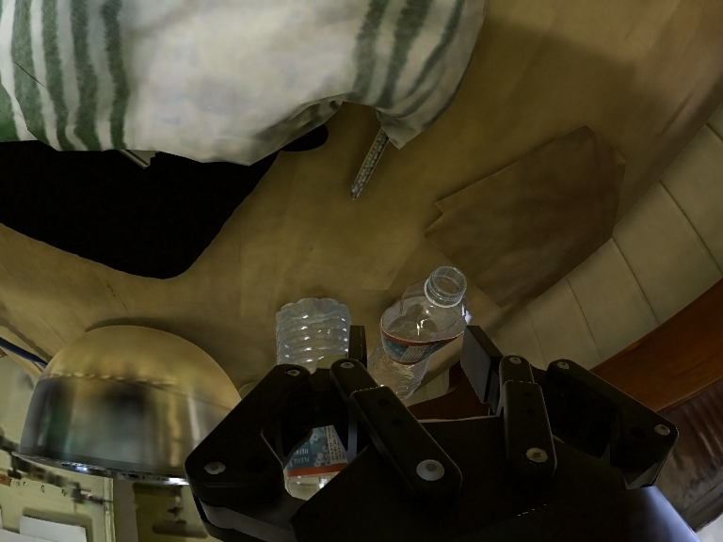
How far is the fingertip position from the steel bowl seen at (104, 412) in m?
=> 0.213 meters
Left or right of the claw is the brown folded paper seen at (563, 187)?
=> right
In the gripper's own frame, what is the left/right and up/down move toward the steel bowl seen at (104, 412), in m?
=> 0.202 meters left; 0.067 meters down
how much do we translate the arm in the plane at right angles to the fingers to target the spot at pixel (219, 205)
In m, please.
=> 0.099 meters left; 0.065 meters up
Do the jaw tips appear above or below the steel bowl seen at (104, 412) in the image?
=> above
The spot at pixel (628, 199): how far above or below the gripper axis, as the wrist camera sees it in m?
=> 0.075 meters up
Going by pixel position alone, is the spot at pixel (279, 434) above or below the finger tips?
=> below
